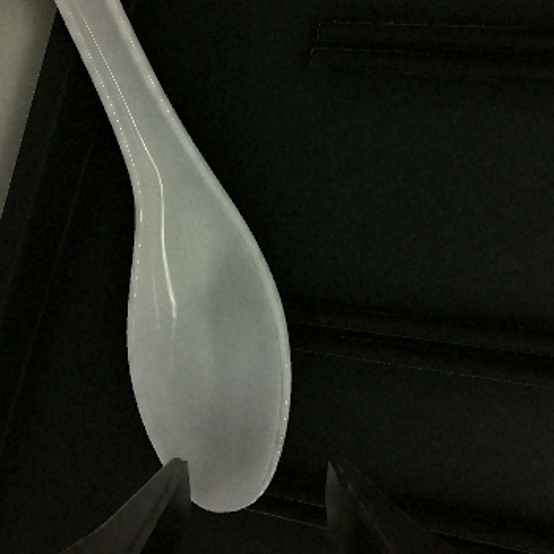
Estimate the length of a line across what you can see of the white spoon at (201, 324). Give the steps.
Real size ≈ 10.6 cm
Endpoints: (125, 12), (246, 506)
Apparent size = √((246 - 125)² + (506 - 12)²) = 509 px
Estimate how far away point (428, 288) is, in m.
0.157
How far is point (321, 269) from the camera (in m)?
0.161
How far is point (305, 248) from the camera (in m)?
0.161
